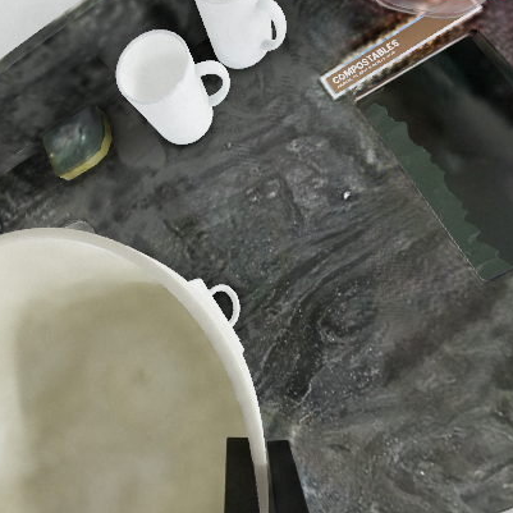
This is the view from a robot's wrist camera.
A gripper closing on the yellow green sponge at (83,143) needs an opening of about 4 inches.
